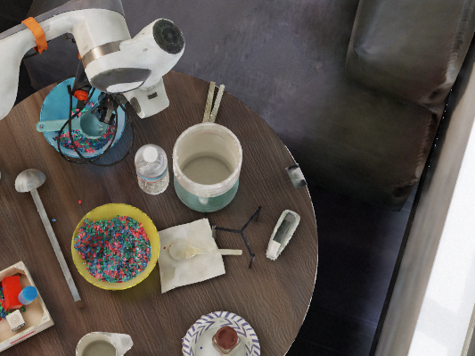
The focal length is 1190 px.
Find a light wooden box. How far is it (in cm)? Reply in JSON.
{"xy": [33, 318], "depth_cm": 236.8}
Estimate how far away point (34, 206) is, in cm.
243.9
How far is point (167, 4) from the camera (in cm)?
326.7
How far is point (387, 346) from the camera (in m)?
3.004
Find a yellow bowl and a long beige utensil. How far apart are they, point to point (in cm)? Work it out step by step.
Yellow bowl: at (97, 213), depth ≈ 237.7 cm
Long beige utensil: at (210, 94), depth ≈ 249.5 cm
Gap across the image ≈ 33.7 cm
Depth gap = 249.5 - 237.7 = 11.8 cm
Distance = √(gap across the image² + depth gap²) = √(33.7² + 11.8²) = 35.7 cm
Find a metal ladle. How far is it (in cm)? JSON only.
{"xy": [25, 180], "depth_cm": 239.9}
